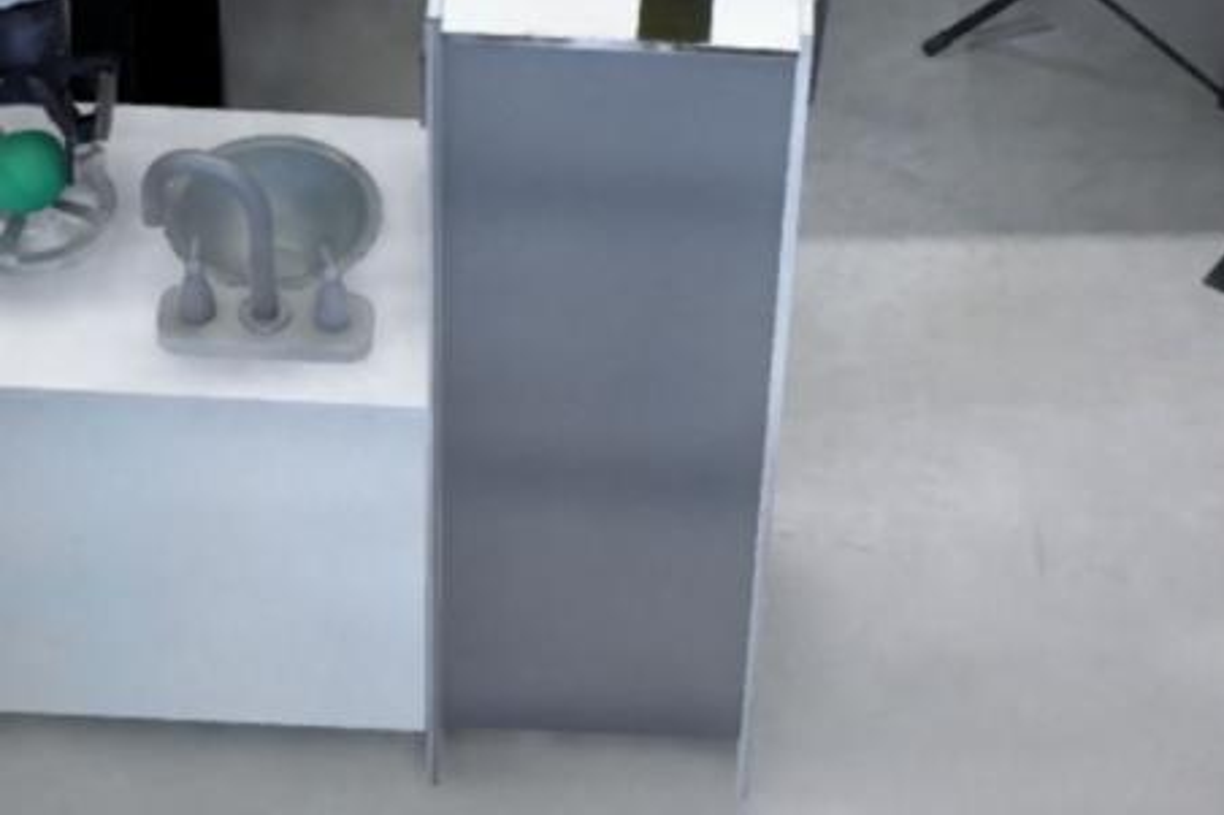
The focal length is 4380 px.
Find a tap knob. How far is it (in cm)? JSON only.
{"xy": [199, 310], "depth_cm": 319.0}
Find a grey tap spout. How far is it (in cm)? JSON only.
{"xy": [199, 166], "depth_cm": 310.9}
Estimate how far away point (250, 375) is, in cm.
319.0
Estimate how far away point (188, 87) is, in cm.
370.4
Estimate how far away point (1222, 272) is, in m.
3.954
